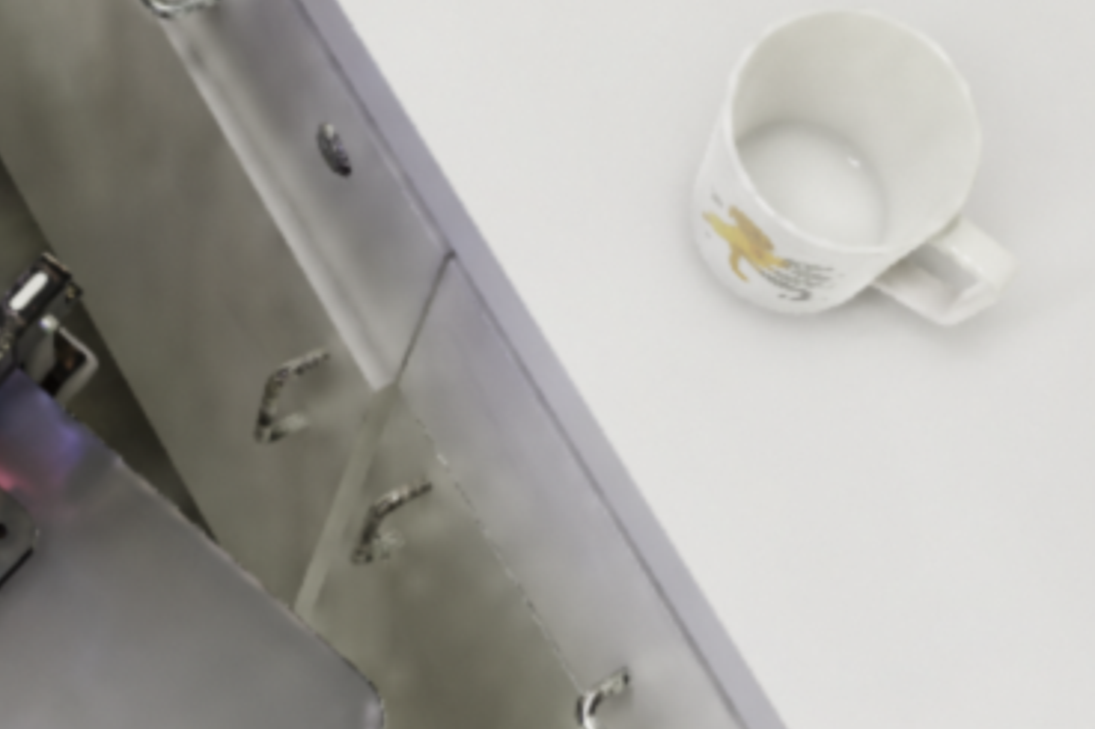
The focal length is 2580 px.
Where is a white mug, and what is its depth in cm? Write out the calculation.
Position in the image: (816, 171)
Edges: (851, 296), (872, 9)
Size in pixels = √((872 − 851)² + (296 − 9)²) = 288 px
Physical size ≈ 10.5 cm
Distance from the camera = focal length × physical size ÷ size in pixels = 2580 × 10.5 ÷ 288 = 94.1 cm
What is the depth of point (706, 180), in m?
0.945
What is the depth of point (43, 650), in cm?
95.4
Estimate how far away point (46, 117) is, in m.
1.538
